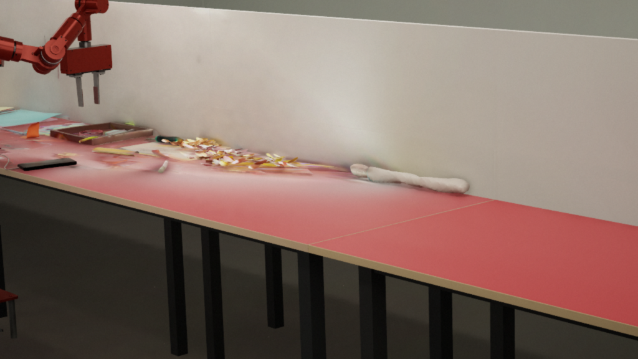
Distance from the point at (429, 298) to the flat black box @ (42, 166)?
The point at (429, 298) lies at a distance from the flat black box @ (42, 166) of about 119 cm.
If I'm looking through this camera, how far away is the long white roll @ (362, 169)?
From the viewpoint of this photo, the long white roll @ (362, 169) is 379 cm away.
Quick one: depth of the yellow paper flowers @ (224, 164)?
Measured from the camera, the yellow paper flowers @ (224, 164) is 398 cm away.
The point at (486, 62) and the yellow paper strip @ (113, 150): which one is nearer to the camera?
Measured from the camera, the closer of the point at (486, 62) and the yellow paper strip @ (113, 150) is the point at (486, 62).
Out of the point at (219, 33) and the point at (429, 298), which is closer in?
Of the point at (219, 33) and the point at (429, 298), the shallower in depth is the point at (429, 298).
